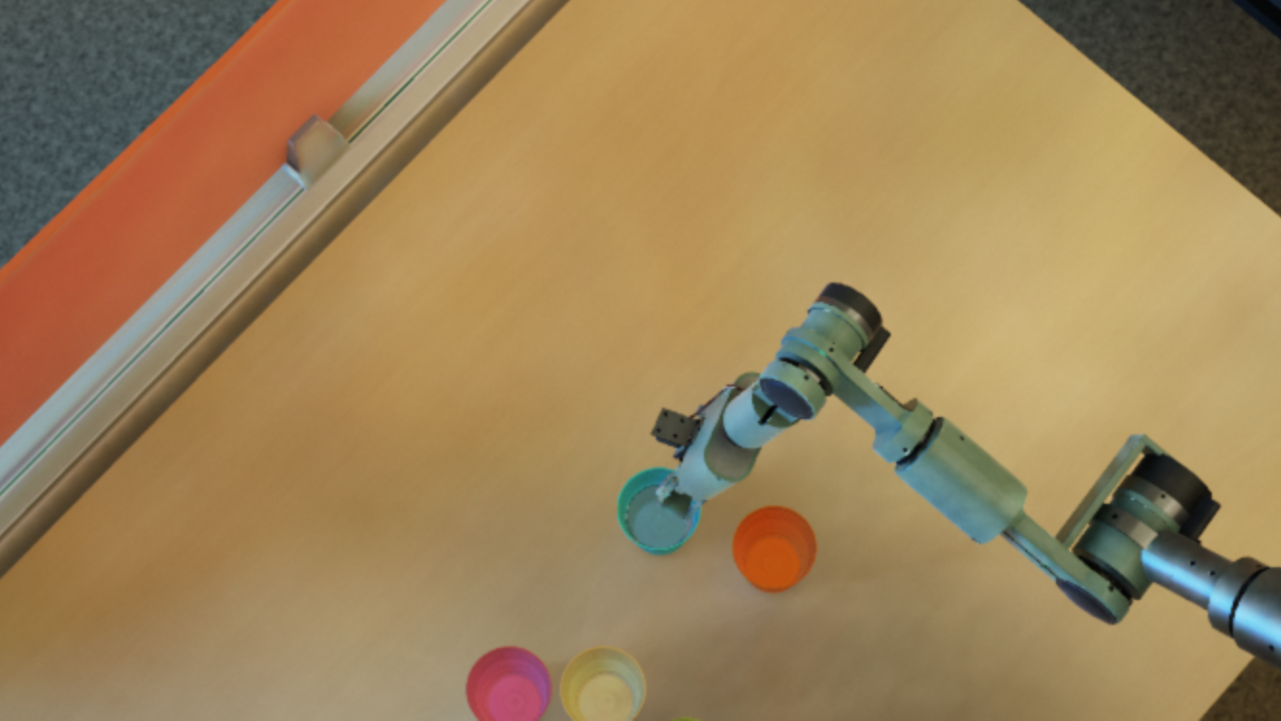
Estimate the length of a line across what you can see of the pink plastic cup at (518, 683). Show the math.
Real size ≈ 7.8 cm
Endpoints: (465, 683), (552, 683)
Size in the image = 552 - 465 = 87 px
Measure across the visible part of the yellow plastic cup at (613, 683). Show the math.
Real size ≈ 7.7 cm
Endpoints: (560, 683), (645, 683)
Size in the image = 645 - 560 = 85 px
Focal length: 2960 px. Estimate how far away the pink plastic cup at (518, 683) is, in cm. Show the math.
Distance = focal length × real size / size in the image = 2960 × 7.8 / 87 = 265.4 cm
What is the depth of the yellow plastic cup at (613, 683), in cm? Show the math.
Distance = focal length × real size / size in the image = 2960 × 7.7 / 85 = 268.1 cm
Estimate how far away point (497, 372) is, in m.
2.822
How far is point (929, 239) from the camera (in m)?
2.854
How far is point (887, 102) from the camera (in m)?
2.895
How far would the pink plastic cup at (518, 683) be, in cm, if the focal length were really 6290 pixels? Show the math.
Distance = focal length × real size / size in the image = 6290 × 7.8 / 87 = 563.9 cm
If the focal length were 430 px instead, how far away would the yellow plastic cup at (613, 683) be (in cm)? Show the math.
Distance = focal length × real size / size in the image = 430 × 7.7 / 85 = 39.0 cm
